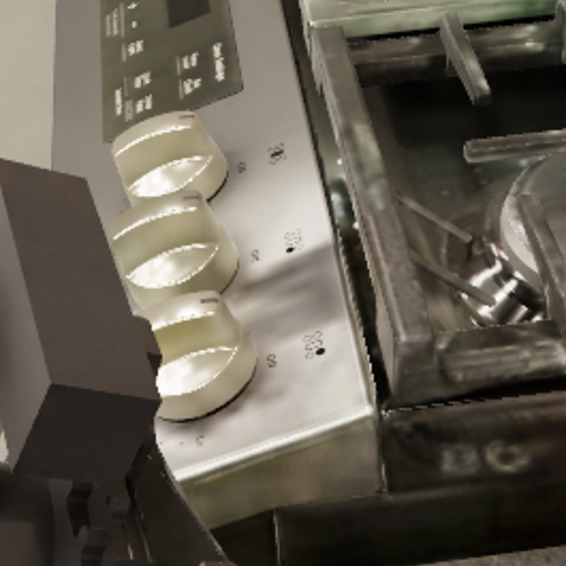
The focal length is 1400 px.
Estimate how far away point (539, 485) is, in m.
0.556
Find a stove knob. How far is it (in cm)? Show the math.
Position in the image: (165, 268)
Endpoints: (121, 270), (226, 230)
Apparent span = sqrt((226 - 121)^2 + (270 - 230)^2) = 112 px
Real span: about 4.8 cm
Distance from the camera = focal length * real span / apparent span = 1400 * 4.8 / 112 = 60.0 cm
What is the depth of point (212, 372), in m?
0.537
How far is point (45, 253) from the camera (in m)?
0.325
